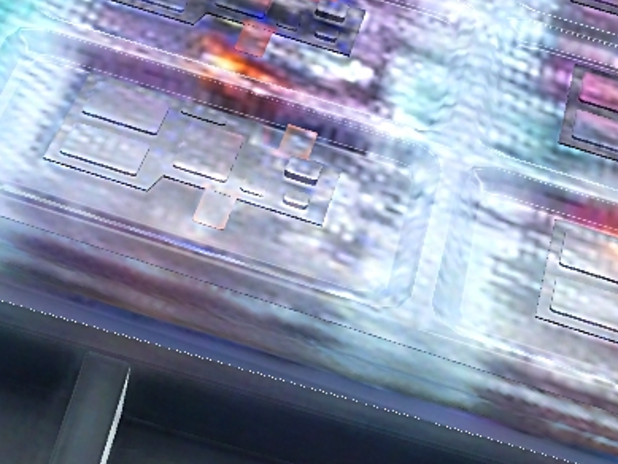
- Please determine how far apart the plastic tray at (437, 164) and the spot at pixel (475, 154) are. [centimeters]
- Around 1.6cm, point to point.
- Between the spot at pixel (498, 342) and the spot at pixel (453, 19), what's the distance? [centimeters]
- Roughly 17.0cm.
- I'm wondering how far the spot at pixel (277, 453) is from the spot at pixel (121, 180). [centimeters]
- Roughly 10.9cm.
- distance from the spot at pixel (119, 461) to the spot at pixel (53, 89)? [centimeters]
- Close to 14.9cm.
